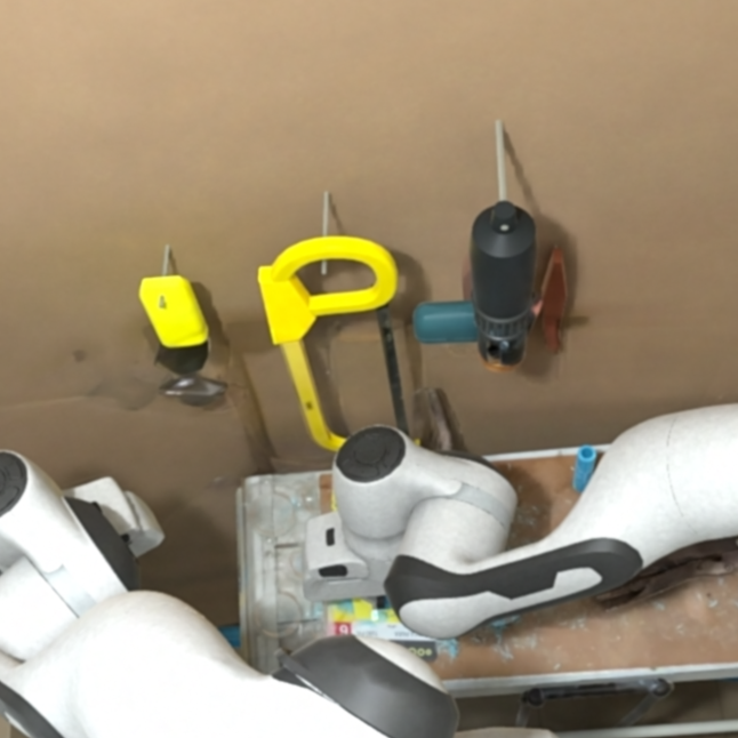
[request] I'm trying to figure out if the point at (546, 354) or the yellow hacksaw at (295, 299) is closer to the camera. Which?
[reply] yellow hacksaw at (295, 299)
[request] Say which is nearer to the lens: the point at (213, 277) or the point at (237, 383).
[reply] point at (213, 277)
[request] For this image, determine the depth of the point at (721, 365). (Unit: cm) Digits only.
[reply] 149
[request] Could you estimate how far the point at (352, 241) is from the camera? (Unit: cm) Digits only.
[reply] 108
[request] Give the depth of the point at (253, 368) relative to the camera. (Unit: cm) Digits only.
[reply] 143
